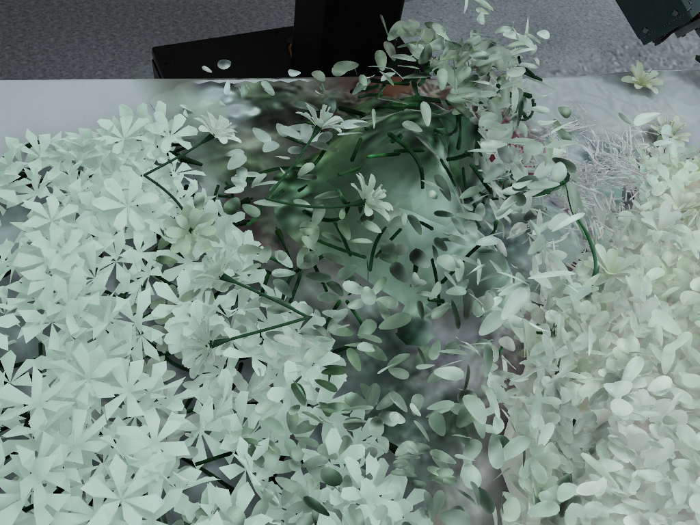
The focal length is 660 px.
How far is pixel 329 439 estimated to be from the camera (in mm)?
327

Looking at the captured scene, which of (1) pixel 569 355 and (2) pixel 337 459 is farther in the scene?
(1) pixel 569 355

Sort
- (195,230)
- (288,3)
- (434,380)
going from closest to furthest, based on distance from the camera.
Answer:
1. (434,380)
2. (195,230)
3. (288,3)

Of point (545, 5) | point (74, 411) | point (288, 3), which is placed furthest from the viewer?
point (545, 5)

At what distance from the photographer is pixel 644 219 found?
0.43 m

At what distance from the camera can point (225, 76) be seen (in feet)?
4.47

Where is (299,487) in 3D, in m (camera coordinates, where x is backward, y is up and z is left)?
(-0.319, -0.109, 0.025)

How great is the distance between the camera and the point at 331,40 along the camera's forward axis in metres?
1.06

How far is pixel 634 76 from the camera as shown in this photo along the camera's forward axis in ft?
1.93

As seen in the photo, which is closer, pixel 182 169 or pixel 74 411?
pixel 74 411

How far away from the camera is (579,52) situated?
2046 millimetres

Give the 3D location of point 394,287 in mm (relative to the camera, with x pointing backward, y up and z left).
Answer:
(-421, -16, -28)

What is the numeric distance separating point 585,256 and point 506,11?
1.91 meters

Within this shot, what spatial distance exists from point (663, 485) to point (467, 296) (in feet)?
0.46

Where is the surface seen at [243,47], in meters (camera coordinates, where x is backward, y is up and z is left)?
(-1.427, 0.463, 0.231)

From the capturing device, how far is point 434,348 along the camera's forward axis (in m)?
0.35

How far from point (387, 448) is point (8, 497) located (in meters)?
0.17

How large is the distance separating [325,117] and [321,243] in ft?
0.26

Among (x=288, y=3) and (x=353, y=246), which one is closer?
(x=353, y=246)

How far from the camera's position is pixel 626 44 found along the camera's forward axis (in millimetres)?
2105

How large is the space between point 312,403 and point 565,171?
177 millimetres

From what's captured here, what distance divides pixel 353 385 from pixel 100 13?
5.913 ft

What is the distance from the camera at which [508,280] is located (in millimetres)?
404
